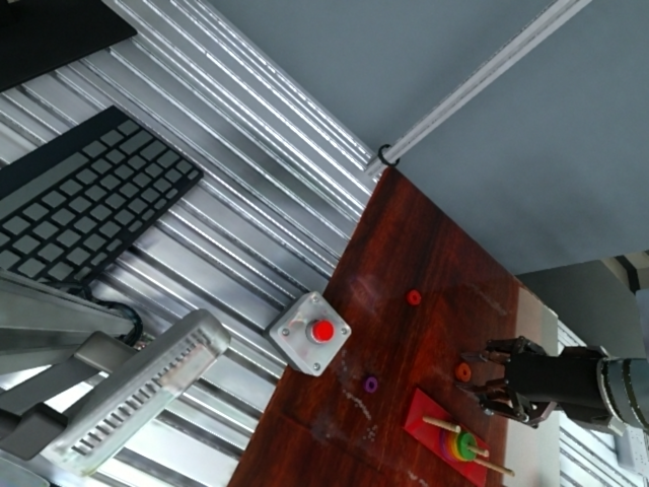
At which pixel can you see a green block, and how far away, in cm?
[462,443], 38.2 cm

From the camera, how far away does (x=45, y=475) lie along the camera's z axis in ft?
0.748

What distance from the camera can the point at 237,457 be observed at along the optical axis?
30.3 cm

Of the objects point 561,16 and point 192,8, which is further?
point 192,8

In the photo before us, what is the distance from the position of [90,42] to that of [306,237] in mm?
387

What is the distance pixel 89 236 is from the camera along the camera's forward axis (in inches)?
10.97

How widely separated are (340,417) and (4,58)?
592mm

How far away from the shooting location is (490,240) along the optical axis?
0.624m

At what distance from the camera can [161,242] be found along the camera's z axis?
0.323 meters

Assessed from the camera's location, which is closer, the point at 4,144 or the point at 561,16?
the point at 561,16

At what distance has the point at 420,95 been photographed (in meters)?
0.452

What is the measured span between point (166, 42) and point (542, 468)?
3.272 feet

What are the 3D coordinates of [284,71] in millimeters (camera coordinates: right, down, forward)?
(-77, -331, 506)

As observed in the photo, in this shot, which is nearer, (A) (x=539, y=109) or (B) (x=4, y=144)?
(B) (x=4, y=144)

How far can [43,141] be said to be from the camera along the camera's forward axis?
0.301 metres

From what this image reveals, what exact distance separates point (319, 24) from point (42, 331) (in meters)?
0.526

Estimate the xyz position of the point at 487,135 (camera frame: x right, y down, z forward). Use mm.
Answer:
(280, -186, 453)

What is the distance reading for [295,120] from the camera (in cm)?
48.2
